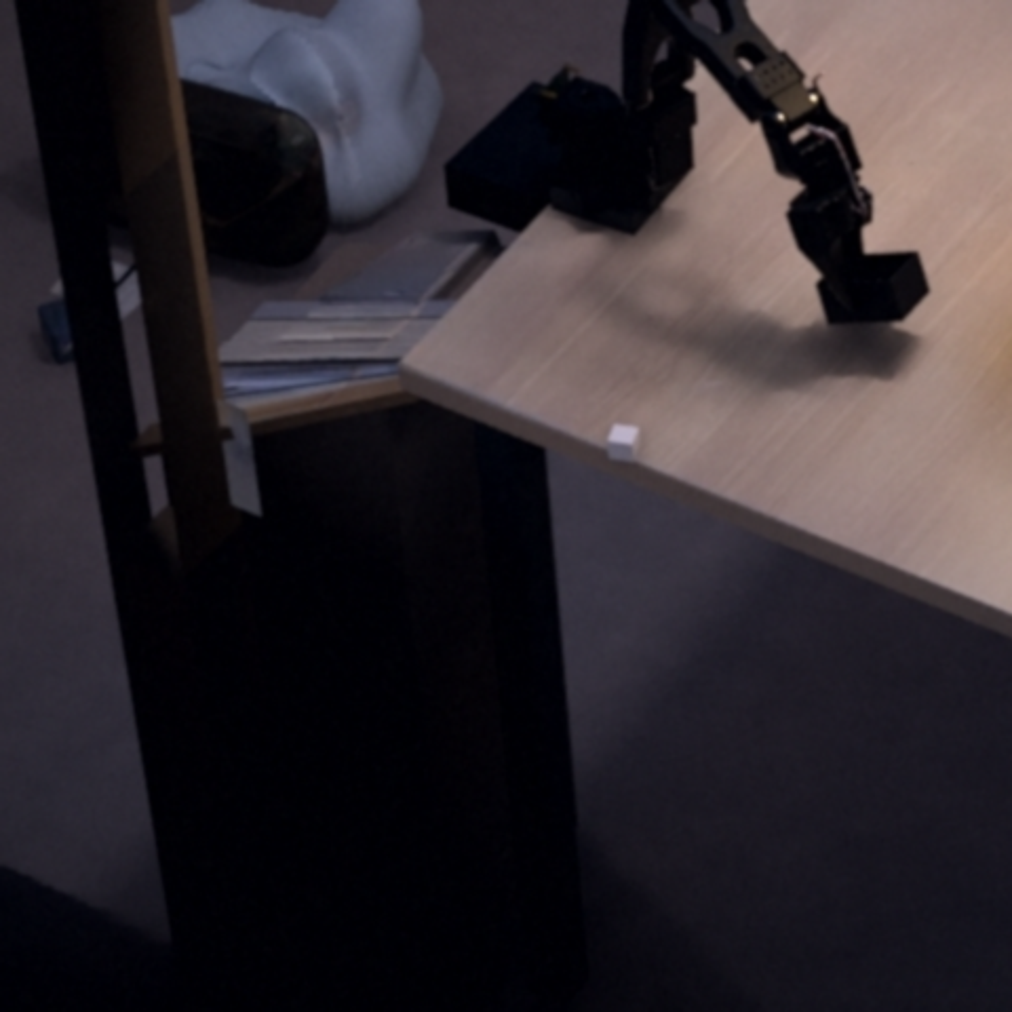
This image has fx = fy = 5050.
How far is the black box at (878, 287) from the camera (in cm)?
394.3
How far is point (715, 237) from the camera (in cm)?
408.5
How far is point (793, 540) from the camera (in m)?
3.840
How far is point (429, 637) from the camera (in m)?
4.234
